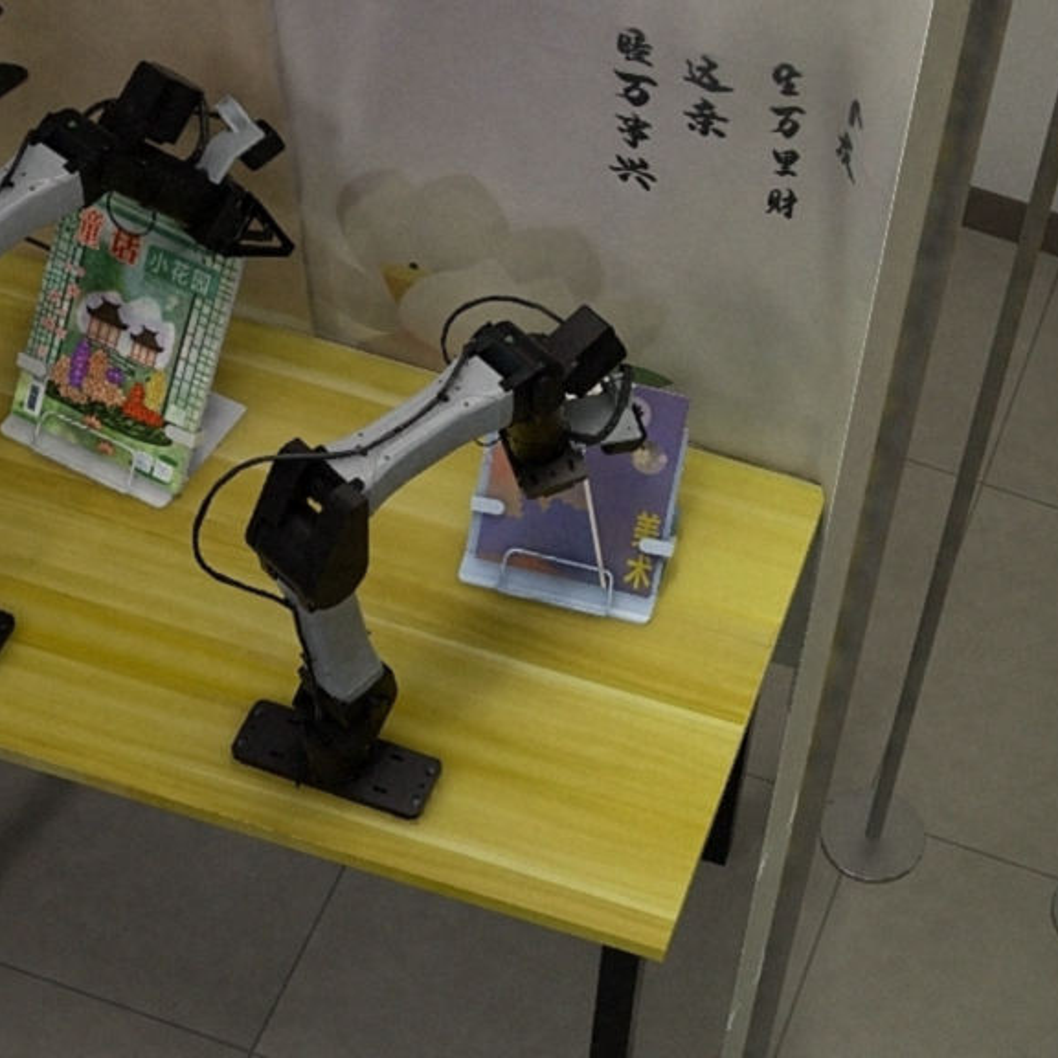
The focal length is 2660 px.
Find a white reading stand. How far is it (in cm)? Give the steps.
Pixel: (46, 447)
Edge pixels: (9, 415), (174, 492)
Size in the image = √((174 - 9)² + (492 - 415)²) = 182 px
Real size ≈ 20.4 cm
Depth = focal length · real size / size in the image = 2660 · 20.4 / 182 = 298.2 cm
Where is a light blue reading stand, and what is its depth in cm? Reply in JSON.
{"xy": [474, 574], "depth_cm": 278.3}
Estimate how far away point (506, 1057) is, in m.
3.268
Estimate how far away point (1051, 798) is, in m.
3.587
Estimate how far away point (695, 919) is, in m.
3.413
